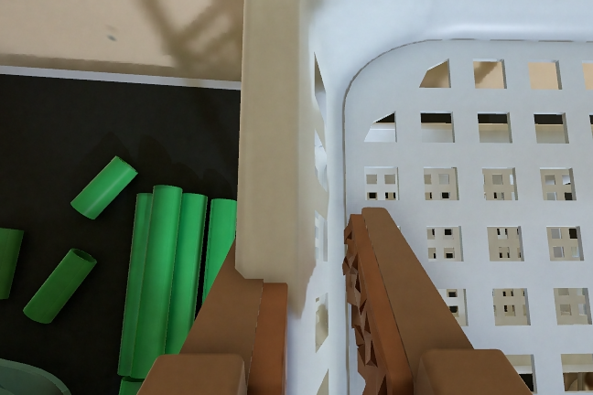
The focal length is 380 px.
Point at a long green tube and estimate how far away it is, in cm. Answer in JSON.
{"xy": [151, 309], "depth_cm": 39.0}
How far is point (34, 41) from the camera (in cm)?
47.0
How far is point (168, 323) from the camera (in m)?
0.409
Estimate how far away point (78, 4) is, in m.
0.394
